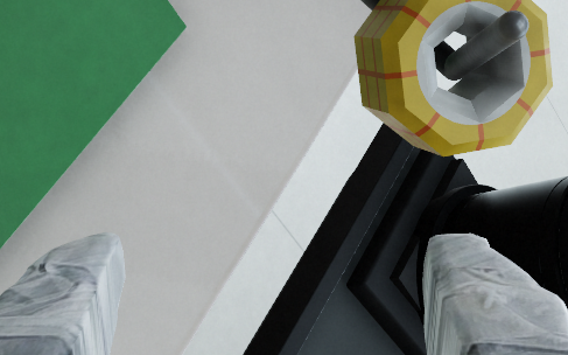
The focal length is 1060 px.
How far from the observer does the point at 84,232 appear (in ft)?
0.987

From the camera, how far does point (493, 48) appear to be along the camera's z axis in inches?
6.27

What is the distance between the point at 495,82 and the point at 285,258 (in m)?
1.569

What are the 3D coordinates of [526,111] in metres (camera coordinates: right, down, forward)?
(0.038, -0.010, 0.167)

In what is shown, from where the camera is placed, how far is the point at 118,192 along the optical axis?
31.0 centimetres

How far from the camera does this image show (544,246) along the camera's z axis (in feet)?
1.477

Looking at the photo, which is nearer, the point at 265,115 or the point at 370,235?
the point at 265,115

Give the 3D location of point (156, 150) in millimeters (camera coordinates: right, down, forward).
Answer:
(-39, -8, 322)

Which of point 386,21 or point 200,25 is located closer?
point 386,21

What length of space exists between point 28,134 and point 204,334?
4.386ft

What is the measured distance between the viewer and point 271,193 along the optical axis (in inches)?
14.03

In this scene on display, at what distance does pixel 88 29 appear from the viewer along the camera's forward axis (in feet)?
0.972

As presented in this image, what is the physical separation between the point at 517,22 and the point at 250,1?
0.212 meters

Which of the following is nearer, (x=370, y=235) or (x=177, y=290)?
(x=177, y=290)

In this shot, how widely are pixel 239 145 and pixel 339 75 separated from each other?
0.059 meters

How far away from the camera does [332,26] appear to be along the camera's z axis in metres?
0.386

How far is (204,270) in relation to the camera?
33.2 cm
